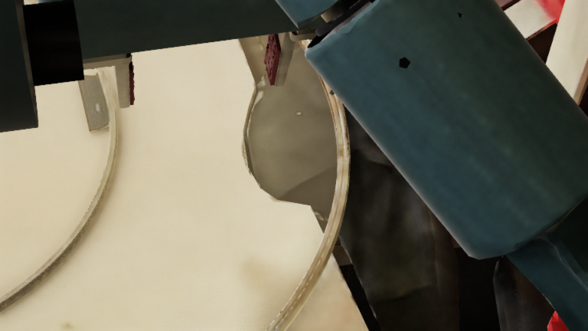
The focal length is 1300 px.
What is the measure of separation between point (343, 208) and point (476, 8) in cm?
40.8

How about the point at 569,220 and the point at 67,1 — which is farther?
the point at 569,220

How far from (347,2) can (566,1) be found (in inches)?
9.89

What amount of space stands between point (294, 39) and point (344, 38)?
0.733 ft

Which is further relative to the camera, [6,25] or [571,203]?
[571,203]

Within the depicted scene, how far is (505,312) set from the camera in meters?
0.92

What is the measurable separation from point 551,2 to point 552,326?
0.627ft

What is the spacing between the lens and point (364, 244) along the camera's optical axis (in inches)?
32.50

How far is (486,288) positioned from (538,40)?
21.56 inches

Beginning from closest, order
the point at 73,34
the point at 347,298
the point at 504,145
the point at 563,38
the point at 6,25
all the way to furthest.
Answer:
the point at 6,25, the point at 73,34, the point at 504,145, the point at 563,38, the point at 347,298

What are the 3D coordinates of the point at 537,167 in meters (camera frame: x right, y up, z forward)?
(0.075, -0.001, 0.401)

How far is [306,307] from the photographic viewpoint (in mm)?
777

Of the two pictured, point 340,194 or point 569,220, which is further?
point 340,194

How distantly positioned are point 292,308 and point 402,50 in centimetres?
37.2

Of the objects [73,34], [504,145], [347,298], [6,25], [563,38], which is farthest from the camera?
[347,298]

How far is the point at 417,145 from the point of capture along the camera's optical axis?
406 millimetres

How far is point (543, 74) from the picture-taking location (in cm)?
41.0

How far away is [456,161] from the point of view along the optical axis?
403mm

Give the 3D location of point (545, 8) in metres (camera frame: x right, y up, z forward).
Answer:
(0.141, 0.088, 0.731)

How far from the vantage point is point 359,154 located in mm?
859

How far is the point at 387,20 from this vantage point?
39.2 centimetres

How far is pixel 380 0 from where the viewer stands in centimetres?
39.2

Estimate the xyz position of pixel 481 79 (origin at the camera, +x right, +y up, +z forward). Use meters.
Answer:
(0.057, 0.026, 0.397)
